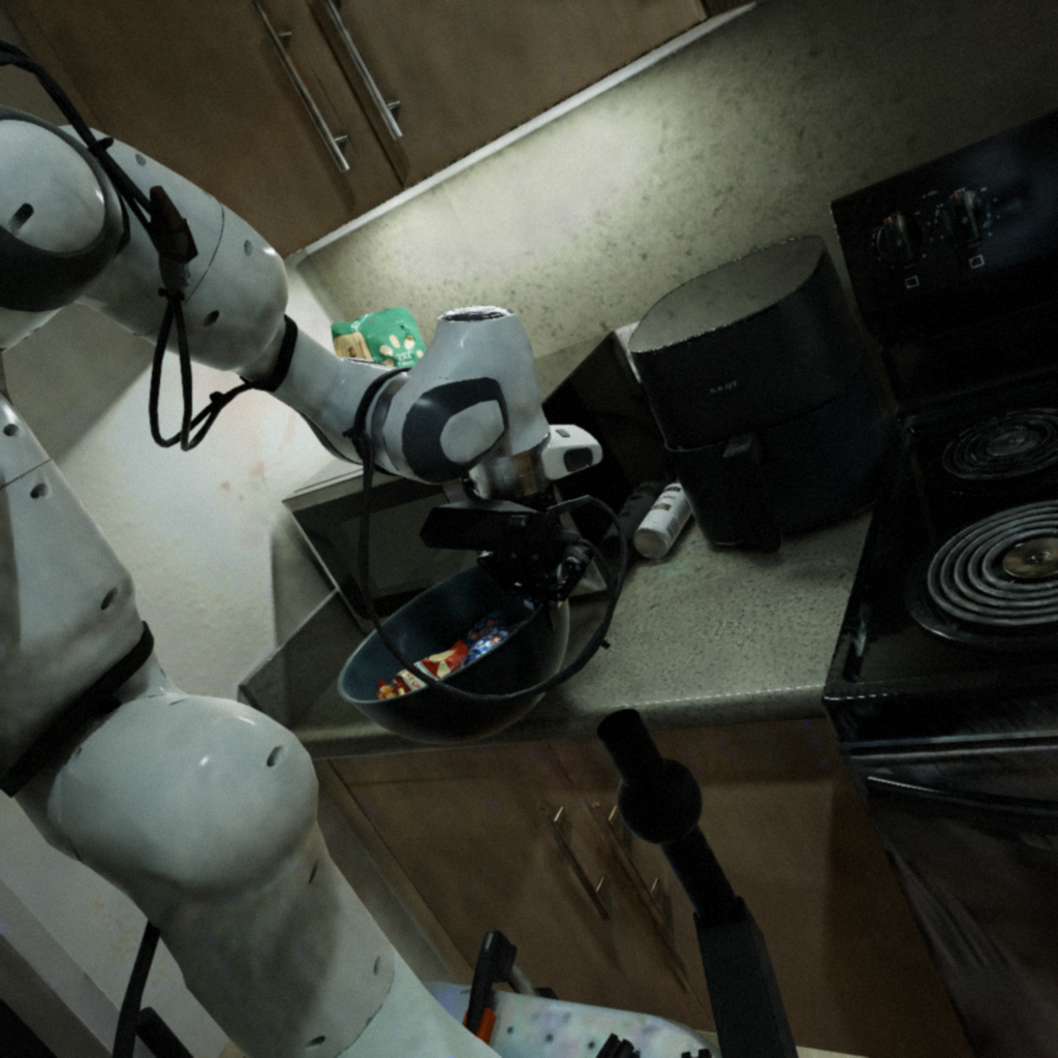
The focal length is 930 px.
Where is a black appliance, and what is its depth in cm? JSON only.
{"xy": [691, 349], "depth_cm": 110.5}
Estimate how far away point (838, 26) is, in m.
1.117
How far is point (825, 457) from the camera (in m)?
1.103
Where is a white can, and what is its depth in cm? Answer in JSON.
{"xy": [661, 533], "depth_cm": 127.9}
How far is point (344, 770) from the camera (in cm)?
137.4
